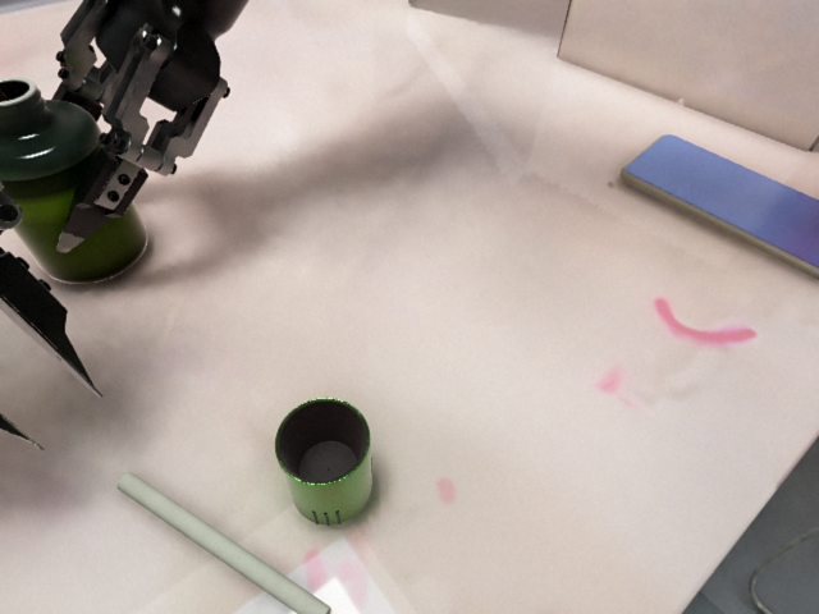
<question>Distance from camera: which is greater, the green cylindrical container or the cable?</question>
<answer>The cable.</answer>
<question>width of the green cylindrical container, in centimeters?</question>
<answer>3.4 centimeters.</answer>
<question>Say which is nearer to the lens: the pale grey-green stick or the blue rectangular slab.</question>
<answer>The pale grey-green stick.</answer>
